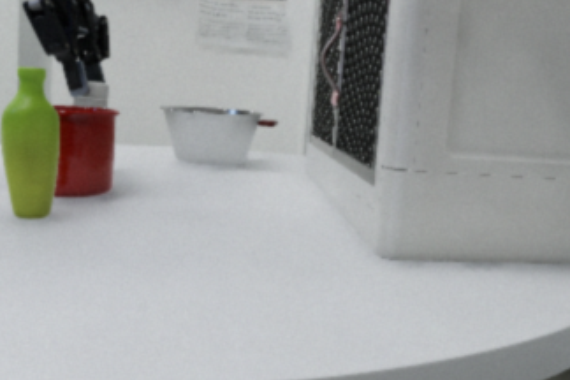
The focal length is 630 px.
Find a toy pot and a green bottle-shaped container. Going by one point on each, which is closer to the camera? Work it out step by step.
Toy pot: at (190, 129), depth ~ 88.1 cm
Green bottle-shaped container: at (21, 145), depth ~ 48.7 cm
Depths: 48.7 < 88.1
Closer to the camera: green bottle-shaped container
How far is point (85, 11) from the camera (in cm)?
72.1
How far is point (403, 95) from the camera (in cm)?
44.2
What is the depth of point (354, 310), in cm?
34.7
